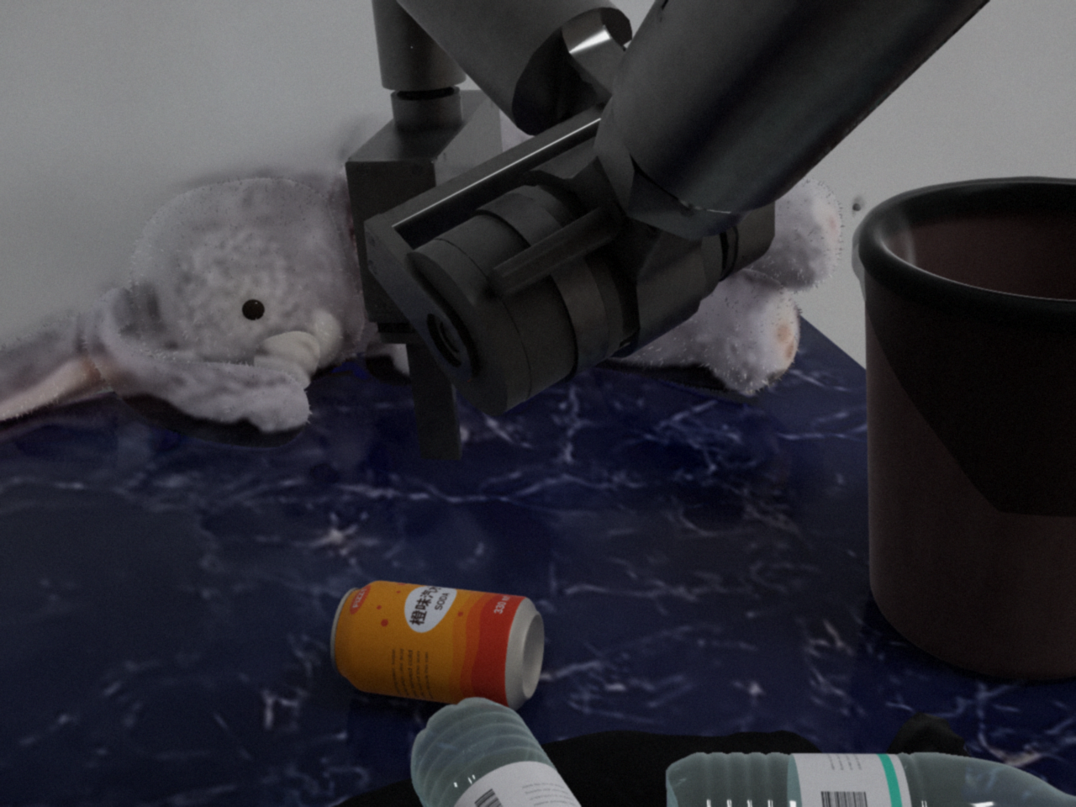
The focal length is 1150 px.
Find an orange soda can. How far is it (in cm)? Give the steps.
Pixel: (393, 624)
Edge pixels: (331, 632), (542, 656)
Size in the image = √((542 - 331)² + (656 - 632)²) = 212 px
Real size ≈ 12.6 cm
Distance from the camera = focal length · real size / size in the image = 1150 · 12.6 / 212 = 68.3 cm
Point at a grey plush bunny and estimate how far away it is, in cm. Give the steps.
Pixel: (243, 347)
Edge pixels: (166, 202), (191, 439)
Size in the image = √((191 - 166)² + (439 - 202)²) = 238 px
Real size ≈ 20.9 cm
Distance from the camera = focal length · real size / size in the image = 1150 · 20.9 / 238 = 101.0 cm
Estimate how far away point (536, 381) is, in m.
0.376
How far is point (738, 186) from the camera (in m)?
0.295
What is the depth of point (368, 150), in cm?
55.6
